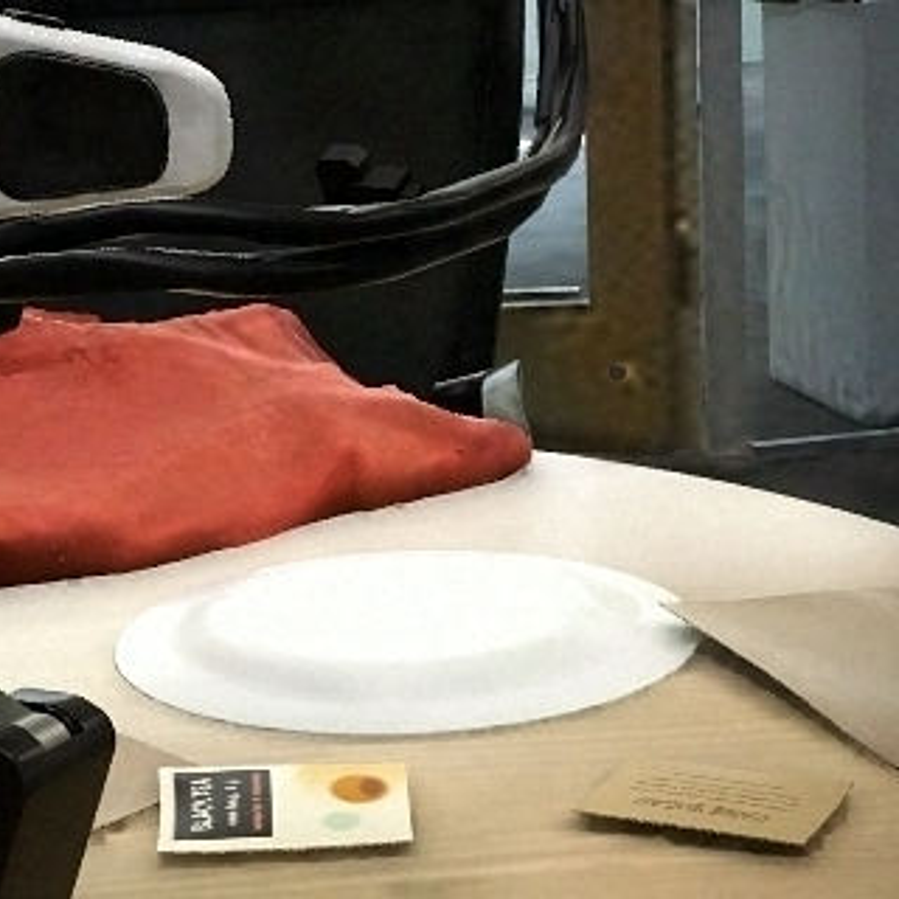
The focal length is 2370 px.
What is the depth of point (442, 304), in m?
1.65
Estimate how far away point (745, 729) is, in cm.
67.7
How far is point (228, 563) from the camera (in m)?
0.88
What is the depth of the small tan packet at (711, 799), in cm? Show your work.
Actual size: about 6.0 cm
Edge pixels: (601, 786), (831, 814)
Size in the image = sqrt((831 - 601)^2 + (814 - 786)^2) = 232 px
Distance = focal length * actual size / size in the image = 2370 * 6.0 / 232 = 61.3 cm
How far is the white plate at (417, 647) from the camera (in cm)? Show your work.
Actual size: about 18.9 cm
Edge pixels: (115, 643), (698, 643)
Size in the image = 698 - 115 = 583 px
Distance = focal length * actual size / size in the image = 2370 * 18.9 / 583 = 76.8 cm
